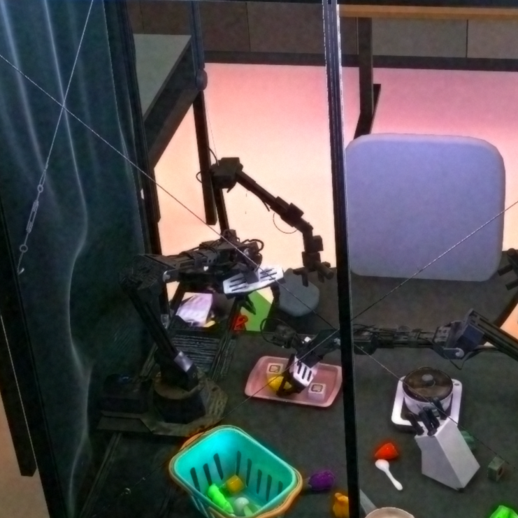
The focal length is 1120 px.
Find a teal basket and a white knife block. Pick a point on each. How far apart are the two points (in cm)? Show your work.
Teal basket: at (226, 441), depth ≈ 245.5 cm
White knife block: at (441, 461), depth ≈ 242.6 cm
Difference across the image ≈ 47.0 cm
Depth difference = 245.5 − 242.6 = 2.9 cm
Total distance = √(difference across the image² + depth difference²) = √(47.0² + 2.9²) = 47.1 cm
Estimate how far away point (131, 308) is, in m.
2.766
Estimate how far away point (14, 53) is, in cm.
201.2
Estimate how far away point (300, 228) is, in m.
2.949
